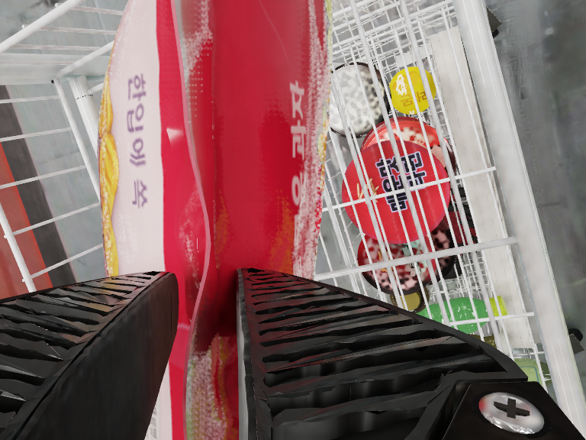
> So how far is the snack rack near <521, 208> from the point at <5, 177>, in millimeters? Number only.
1721
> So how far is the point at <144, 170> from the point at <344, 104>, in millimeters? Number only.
490
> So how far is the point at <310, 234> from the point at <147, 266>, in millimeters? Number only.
39
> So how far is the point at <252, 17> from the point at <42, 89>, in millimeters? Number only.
1618
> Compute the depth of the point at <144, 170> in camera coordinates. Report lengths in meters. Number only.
0.10
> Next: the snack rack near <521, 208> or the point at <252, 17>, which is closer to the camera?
point at <252, 17>
